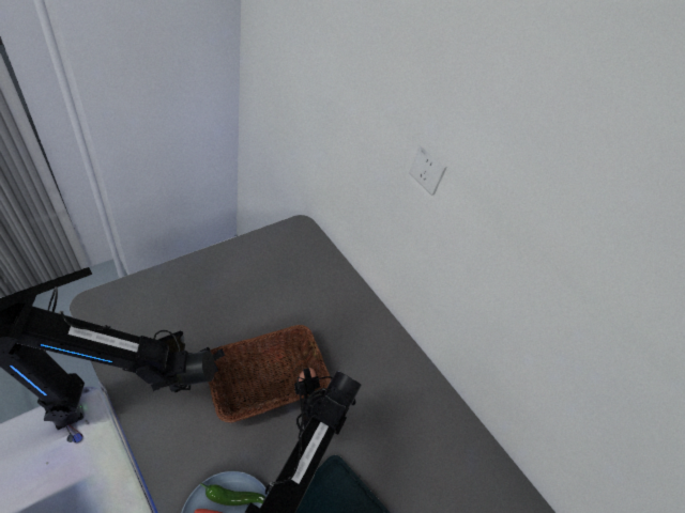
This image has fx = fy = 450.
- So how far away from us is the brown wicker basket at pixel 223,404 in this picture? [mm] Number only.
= 1067
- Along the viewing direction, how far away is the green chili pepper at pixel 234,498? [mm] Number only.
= 965
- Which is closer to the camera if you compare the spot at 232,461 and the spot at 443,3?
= spot at 443,3
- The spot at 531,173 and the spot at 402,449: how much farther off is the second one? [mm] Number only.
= 294
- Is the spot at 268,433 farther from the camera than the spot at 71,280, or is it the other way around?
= spot at 71,280
